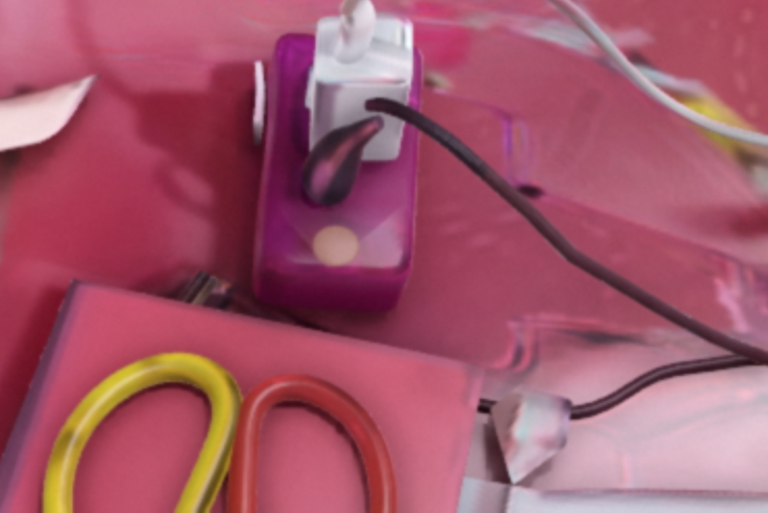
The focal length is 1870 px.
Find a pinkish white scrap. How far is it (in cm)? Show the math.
Location: (538, 414)
Edge pixels: (507, 394), (551, 455)
Apparent size = sqrt((551 - 507)^2 + (455 - 394)^2) = 75 px
True size: about 2.7 cm
Depth = focal length * true size / apparent size = 1870 * 2.7 / 75 = 67.3 cm
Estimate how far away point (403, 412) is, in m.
0.643
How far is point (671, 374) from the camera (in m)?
0.674
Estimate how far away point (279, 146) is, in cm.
67.1
